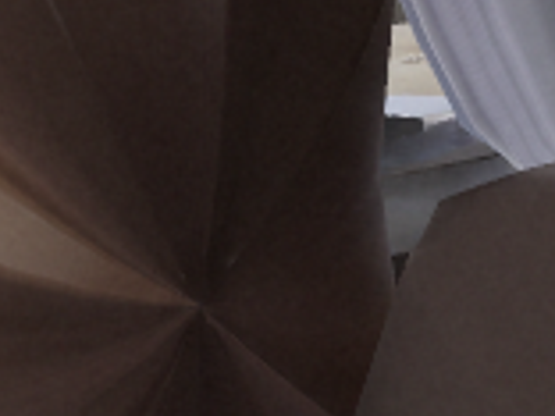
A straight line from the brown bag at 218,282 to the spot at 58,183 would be 0.06 meters long.
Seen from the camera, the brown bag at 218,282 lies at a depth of 1.96 meters.
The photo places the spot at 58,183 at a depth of 1.97 meters.
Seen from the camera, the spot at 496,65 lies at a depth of 2.33 meters.
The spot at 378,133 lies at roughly 2.02 meters from the camera.
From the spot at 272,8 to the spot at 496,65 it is 0.36 meters.
